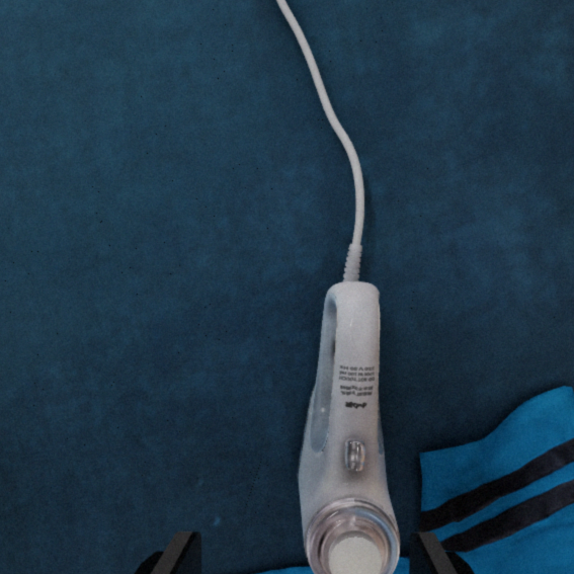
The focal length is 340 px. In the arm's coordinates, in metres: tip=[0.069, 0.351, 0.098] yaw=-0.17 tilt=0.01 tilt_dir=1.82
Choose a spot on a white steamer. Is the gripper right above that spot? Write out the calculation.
White steamer: pixel (345, 415)
Spot straight below the gripper: (309, 403)
Error right in the picture ≈ 0.023 m
Error up in the picture ≈ 0.015 m (as if seen from straight overhead; perspective puts the point's pixel below the landing spot)
Picture right, in the arm's axes = (cos(yaw), sin(yaw)) = (cos(-0.17), sin(-0.17)) = (0.986, -0.169)
Picture up, in the arm's axes = (-sin(yaw), cos(yaw)) = (0.169, 0.986)
Move = error right · picture right + error up · picture up = 0.023 · (0.986, -0.169) + 0.015 · (0.169, 0.986) = (0.025, 0.011) m
Target = tip + move = (0.069, 0.351) + (0.025, 0.011) = (0.094, 0.362) m
Distance to move = √(0.025² + 0.011²) = 0.027 m
Lined up (within 0.02 m)? 0.027 ≥ 0.02, so no
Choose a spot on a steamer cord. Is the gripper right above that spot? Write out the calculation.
Steamer cord: pixel (352, 260)
Spot straight below the gripper: (309, 403)
Error right in the picture ≈ 0.032 m
Error up in the picture ≈ 0.117 m
Picture right, in the arm's axes = (cos(yaw), sin(yaw)) = (cos(-0.17), sin(-0.17)) = (0.986, -0.169)
Picture up, in the arm's axes = (-sin(yaw), cos(yaw)) = (0.169, 0.986)
Move = error right · picture right + error up · picture up = 0.032 · (0.986, -0.169) + 0.117 · (0.169, 0.986) = (0.051, 0.110) m
Target = tip + move = (0.069, 0.351) + (0.051, 0.110) = (0.120, 0.461) m
Distance to move = √(0.051² + 0.110²) = 0.121 m
Lined up (within 0.02 m)? 0.121 ≥ 0.02, so no
